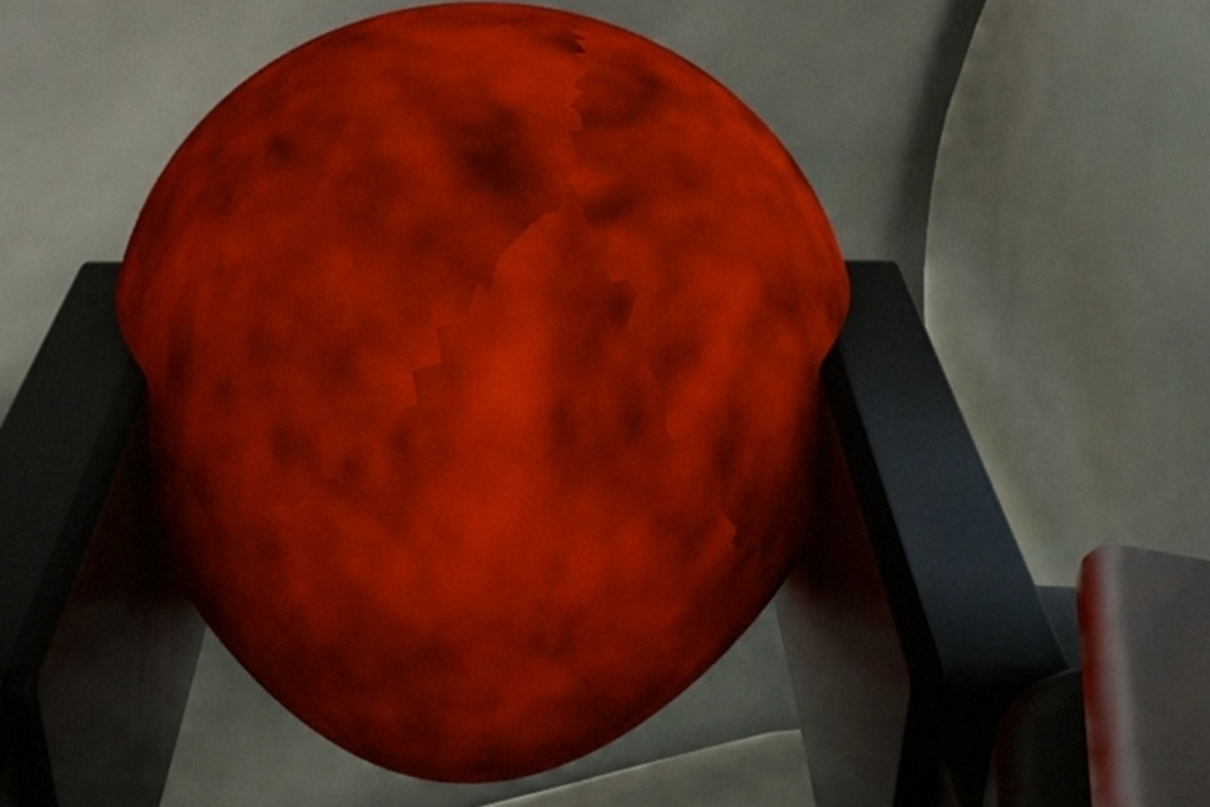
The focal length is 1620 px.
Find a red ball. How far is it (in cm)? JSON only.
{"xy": [506, 550], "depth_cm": 7.3}
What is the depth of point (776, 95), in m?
0.184
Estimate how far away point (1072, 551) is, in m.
0.154
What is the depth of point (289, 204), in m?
0.081
